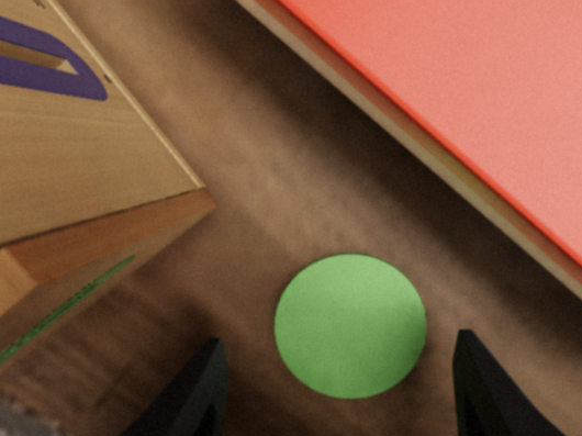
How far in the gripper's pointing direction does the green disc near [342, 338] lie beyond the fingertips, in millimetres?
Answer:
15 millimetres
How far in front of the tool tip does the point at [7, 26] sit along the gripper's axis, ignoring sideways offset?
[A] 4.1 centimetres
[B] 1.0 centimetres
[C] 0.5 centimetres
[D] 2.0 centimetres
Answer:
D
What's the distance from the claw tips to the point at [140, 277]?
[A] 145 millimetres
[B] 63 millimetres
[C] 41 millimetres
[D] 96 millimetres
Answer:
B
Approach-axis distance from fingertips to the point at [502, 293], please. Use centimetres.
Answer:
2.3 centimetres
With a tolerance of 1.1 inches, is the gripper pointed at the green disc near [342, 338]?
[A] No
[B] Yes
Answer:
B
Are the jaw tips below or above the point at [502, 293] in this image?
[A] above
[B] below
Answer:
B
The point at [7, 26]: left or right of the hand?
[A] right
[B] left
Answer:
B
